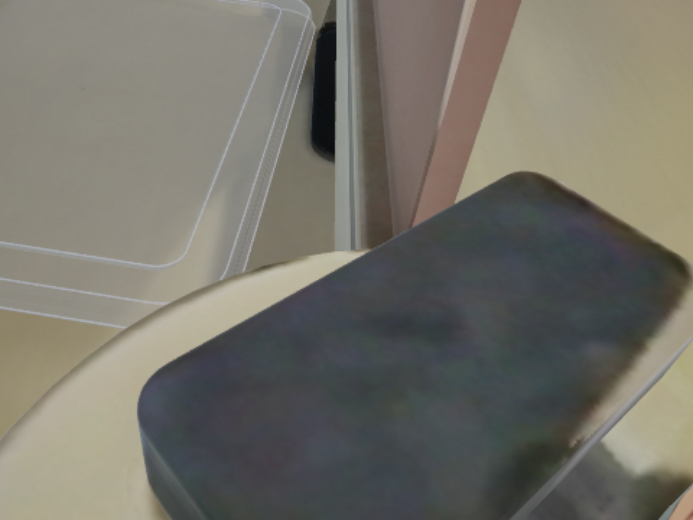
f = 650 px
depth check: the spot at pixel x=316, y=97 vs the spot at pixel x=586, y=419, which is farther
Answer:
Of the two, the spot at pixel x=316, y=97 and the spot at pixel x=586, y=419, the farther is the spot at pixel x=316, y=97.
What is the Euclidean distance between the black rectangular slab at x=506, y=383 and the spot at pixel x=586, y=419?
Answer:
The Euclidean distance from the black rectangular slab at x=506, y=383 to the spot at pixel x=586, y=419 measures 0.5 inches.
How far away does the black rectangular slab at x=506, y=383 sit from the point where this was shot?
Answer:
Measured from the camera, the black rectangular slab at x=506, y=383 is 4.2 inches away.
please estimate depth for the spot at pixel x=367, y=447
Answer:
The range from the camera to the spot at pixel x=367, y=447 is 3.7 inches.
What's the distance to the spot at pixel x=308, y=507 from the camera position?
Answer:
Along the camera's viewing axis, the spot at pixel x=308, y=507 is 3.4 inches out.
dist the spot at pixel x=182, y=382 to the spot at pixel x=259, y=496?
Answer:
The 3D distance between the spot at pixel x=182, y=382 and the spot at pixel x=259, y=496 comes to 0.8 inches.
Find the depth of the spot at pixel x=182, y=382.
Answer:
The range from the camera to the spot at pixel x=182, y=382 is 3.8 inches.
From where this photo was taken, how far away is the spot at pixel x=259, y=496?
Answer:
Measured from the camera, the spot at pixel x=259, y=496 is 3.4 inches away.
